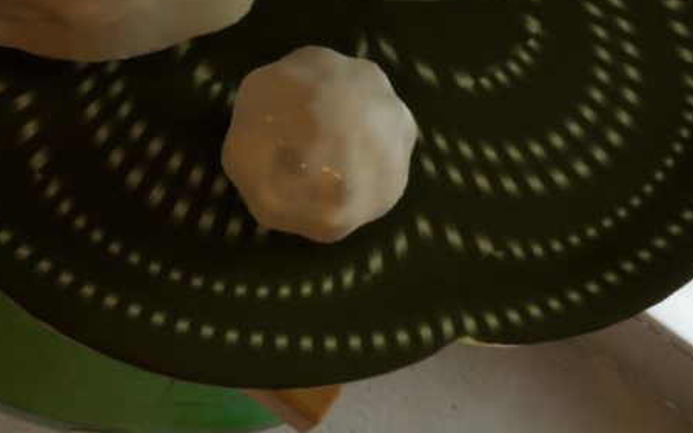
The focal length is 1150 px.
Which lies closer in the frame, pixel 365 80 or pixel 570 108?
pixel 365 80

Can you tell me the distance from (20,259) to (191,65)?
0.237 feet

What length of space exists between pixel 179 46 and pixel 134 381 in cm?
42.8

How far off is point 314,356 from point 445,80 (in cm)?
9.3

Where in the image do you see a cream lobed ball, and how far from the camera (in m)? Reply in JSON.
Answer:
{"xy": [316, 174], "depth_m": 0.273}

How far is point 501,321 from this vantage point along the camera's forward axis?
12.07 inches

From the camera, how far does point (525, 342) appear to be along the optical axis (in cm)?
30.6

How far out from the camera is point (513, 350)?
0.993 metres

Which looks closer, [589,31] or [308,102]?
[308,102]

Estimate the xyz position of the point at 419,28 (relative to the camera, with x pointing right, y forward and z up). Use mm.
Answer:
(21, 336, 55)

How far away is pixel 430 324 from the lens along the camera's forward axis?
30.4 cm

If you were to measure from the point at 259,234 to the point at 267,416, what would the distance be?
43.6 cm

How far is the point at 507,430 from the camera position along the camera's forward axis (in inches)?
38.21

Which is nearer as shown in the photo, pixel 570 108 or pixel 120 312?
pixel 120 312

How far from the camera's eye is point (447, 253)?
0.317 metres

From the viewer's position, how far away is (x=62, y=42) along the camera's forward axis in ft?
0.941

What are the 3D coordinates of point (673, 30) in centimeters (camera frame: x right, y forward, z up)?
(10.1, 35.4, 5.8)

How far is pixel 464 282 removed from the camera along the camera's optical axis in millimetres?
316
